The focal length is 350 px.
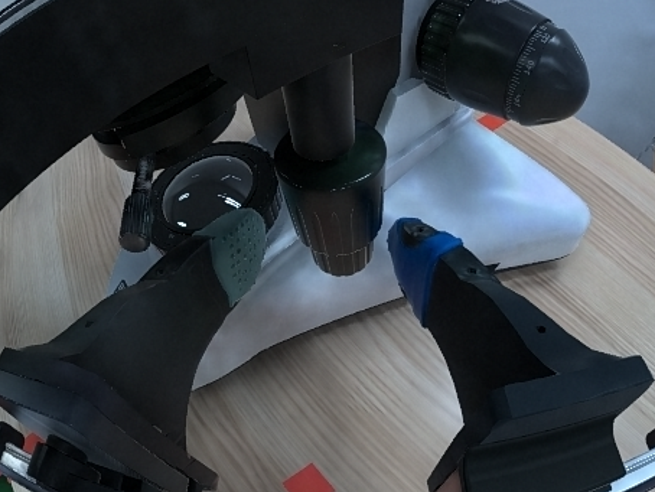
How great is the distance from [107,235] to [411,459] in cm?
27.0

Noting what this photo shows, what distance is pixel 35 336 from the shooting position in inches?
8.18

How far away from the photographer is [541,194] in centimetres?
17.9

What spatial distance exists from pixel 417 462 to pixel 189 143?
0.561ft

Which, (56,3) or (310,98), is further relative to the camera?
(310,98)

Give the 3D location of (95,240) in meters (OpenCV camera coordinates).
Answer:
(-0.195, -0.003, 0.253)

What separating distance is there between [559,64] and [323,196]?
0.331 ft

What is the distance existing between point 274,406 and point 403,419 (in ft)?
0.222

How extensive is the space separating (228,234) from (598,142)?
35.3cm

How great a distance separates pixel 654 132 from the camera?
84.2 centimetres

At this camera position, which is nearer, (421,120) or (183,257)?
(183,257)

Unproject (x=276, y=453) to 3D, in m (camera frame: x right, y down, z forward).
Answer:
(-0.030, 0.107, 0.161)

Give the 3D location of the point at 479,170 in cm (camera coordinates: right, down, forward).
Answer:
(8.6, -4.3, 18.3)

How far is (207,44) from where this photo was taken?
3.9 centimetres

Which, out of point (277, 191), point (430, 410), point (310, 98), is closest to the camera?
point (310, 98)

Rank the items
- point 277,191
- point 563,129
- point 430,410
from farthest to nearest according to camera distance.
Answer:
point 563,129
point 430,410
point 277,191

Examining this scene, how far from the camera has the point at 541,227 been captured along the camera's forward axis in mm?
174

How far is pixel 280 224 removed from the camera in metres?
0.150

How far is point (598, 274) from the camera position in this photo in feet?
0.630

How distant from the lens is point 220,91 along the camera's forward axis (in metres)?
0.084

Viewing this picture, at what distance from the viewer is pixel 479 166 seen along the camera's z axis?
18.4 cm

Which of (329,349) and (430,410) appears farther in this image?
(329,349)
